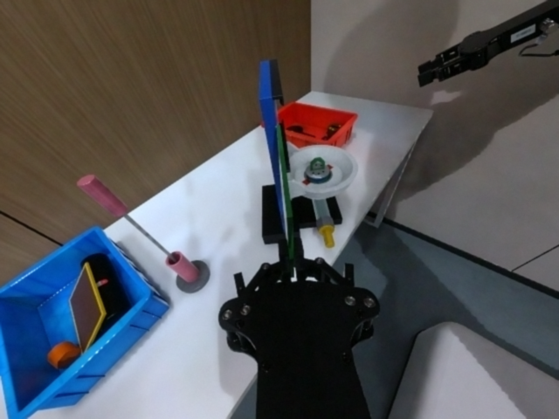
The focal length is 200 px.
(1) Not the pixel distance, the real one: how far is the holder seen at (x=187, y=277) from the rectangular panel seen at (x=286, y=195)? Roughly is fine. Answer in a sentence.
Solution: The 3D distance between the holder seen at (x=187, y=277) and the rectangular panel seen at (x=286, y=195) comes to 31 cm.
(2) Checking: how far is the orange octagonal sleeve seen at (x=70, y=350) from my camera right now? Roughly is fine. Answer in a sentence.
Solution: In camera coordinates, the orange octagonal sleeve seen at (x=70, y=350) has a depth of 31 cm.
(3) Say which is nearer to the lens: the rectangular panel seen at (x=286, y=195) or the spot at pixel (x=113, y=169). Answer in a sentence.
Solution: In the depth comparison of the rectangular panel seen at (x=286, y=195) and the spot at pixel (x=113, y=169), the closer one is the rectangular panel seen at (x=286, y=195).
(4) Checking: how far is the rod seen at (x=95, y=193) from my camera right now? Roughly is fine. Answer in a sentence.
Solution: The camera sees the rod seen at (x=95, y=193) at a depth of 21 cm.
